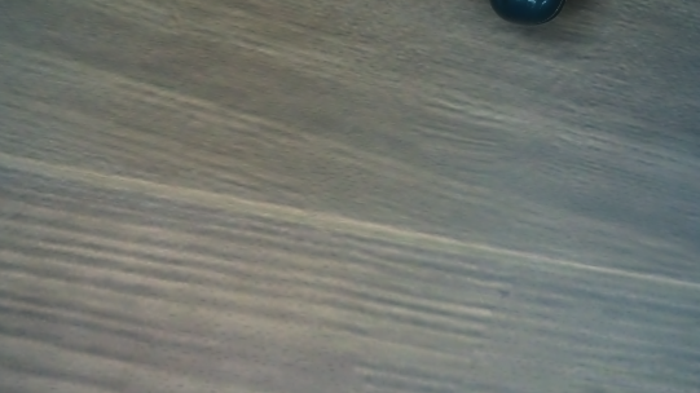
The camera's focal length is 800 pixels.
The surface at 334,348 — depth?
223mm

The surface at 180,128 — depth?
214mm

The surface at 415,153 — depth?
222mm

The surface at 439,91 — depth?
221mm

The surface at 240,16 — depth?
213mm

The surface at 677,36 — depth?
227mm

